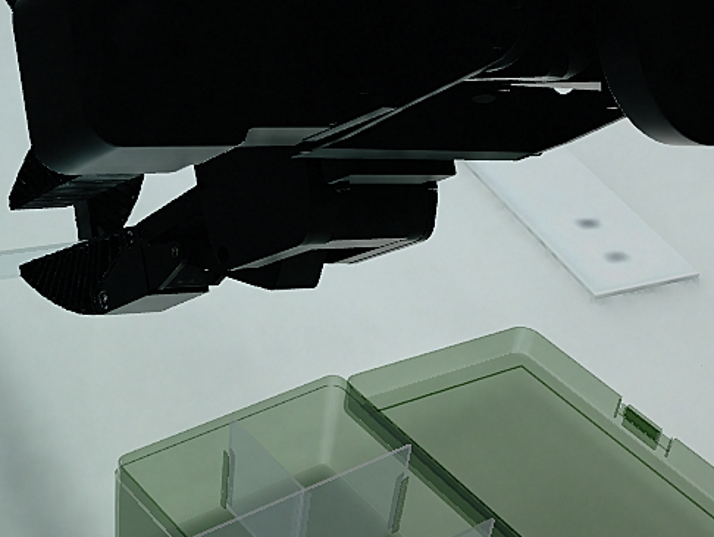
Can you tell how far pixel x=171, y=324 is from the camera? 867 millimeters
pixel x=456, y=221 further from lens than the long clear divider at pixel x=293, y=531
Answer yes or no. yes
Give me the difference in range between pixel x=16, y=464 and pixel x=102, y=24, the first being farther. 355 millimeters
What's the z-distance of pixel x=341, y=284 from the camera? 911 millimeters
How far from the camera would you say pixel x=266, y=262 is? 529 millimeters
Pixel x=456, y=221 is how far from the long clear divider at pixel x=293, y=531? 303 millimeters
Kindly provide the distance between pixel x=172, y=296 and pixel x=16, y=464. 215 millimeters
